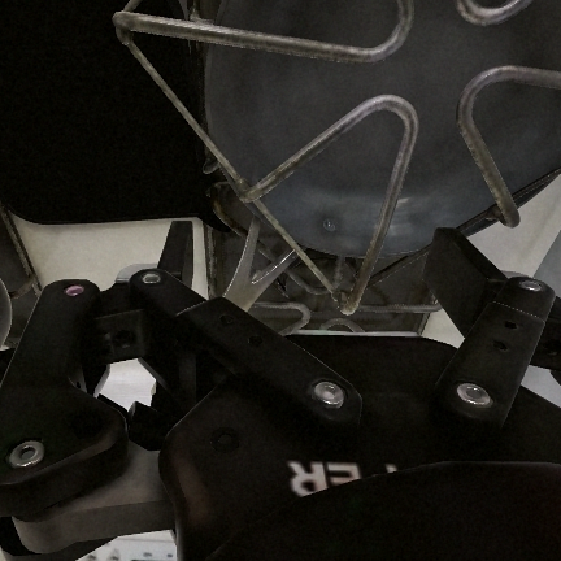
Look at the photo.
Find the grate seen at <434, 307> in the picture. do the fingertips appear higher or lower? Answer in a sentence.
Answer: In the picture, the fingertips appear higher than the grate seen at <434, 307>.
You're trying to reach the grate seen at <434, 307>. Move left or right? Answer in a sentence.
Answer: To center on the grate seen at <434, 307>, the arm must translate right.
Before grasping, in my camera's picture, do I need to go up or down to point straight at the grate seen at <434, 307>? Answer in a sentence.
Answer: In my own camera frame, to point at the grate seen at <434, 307> I have to go down.
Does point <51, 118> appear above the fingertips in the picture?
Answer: Yes.
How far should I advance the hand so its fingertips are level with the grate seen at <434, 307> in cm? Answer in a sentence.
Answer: The fingertips would come level with the grate seen at <434, 307> after a forward move of 16.8 centimeters.
